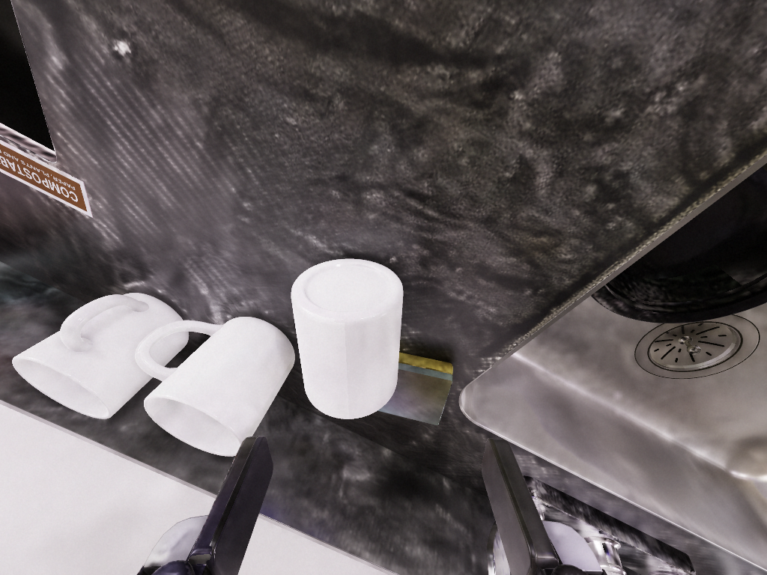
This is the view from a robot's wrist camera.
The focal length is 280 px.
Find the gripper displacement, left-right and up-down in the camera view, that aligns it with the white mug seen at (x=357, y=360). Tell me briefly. Roughly 12mm left and 5mm up.
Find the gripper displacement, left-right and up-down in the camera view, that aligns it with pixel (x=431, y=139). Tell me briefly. Roughly 28mm right and 117mm up.
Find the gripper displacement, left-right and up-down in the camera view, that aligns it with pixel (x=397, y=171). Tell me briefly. Roughly 11mm right and 101mm up.
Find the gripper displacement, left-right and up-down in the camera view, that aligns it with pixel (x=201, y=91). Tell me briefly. Roughly 99mm left and 142mm up.
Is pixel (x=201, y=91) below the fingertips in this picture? No.
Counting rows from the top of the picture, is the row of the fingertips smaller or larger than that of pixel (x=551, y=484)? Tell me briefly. The row number is smaller for the fingertips.
